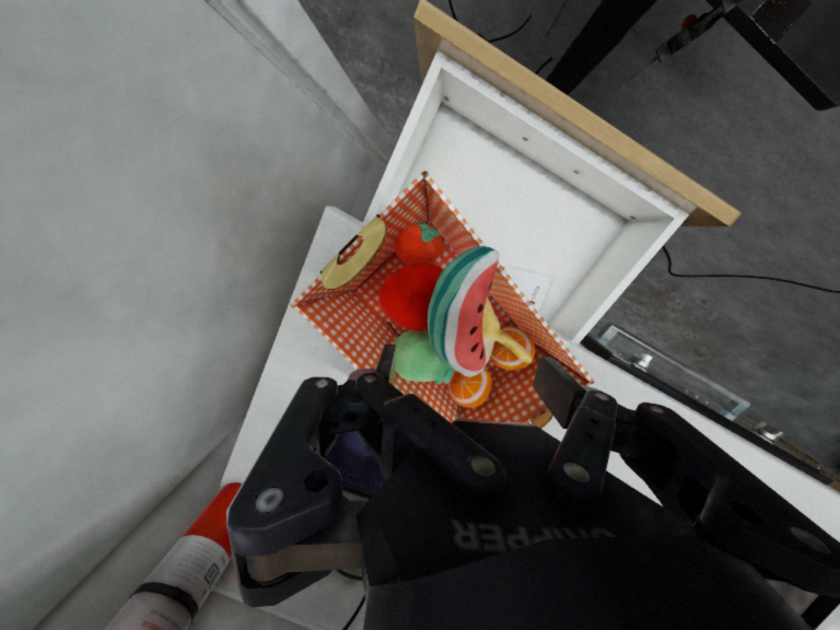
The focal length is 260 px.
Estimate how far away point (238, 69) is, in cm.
22.1
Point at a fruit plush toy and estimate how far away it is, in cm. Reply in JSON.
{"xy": [418, 246], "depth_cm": 27.1}
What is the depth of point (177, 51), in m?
0.177
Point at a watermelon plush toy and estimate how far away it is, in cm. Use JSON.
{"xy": [452, 312], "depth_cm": 21.5}
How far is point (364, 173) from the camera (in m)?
0.611
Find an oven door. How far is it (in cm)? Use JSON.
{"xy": [734, 406], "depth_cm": 68.7}
